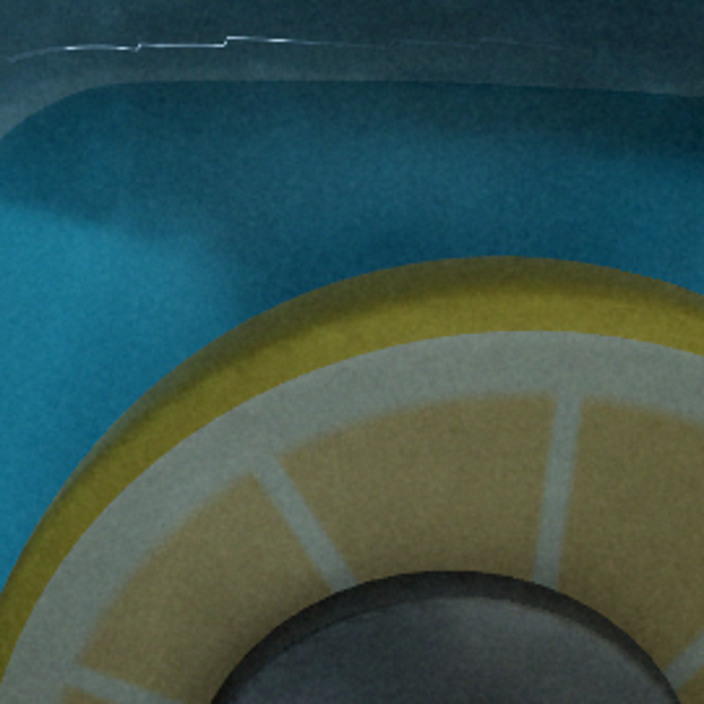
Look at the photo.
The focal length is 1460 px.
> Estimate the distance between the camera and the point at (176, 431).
approximately 6.3cm
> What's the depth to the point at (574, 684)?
approximately 6.3cm
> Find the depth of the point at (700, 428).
approximately 6.3cm
